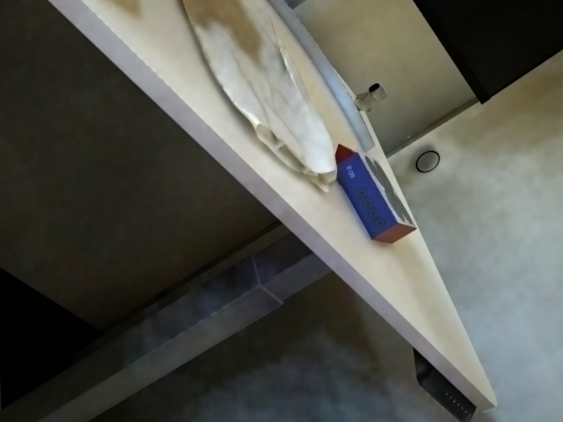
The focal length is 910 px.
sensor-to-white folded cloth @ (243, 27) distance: 1.05 m
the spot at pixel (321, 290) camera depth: 1.85 m
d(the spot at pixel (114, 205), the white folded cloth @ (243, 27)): 0.89 m
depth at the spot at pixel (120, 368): 1.57 m
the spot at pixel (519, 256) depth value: 1.64 m
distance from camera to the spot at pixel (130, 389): 1.62 m
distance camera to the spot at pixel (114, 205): 1.87 m
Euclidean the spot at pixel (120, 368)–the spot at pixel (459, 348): 0.62 m
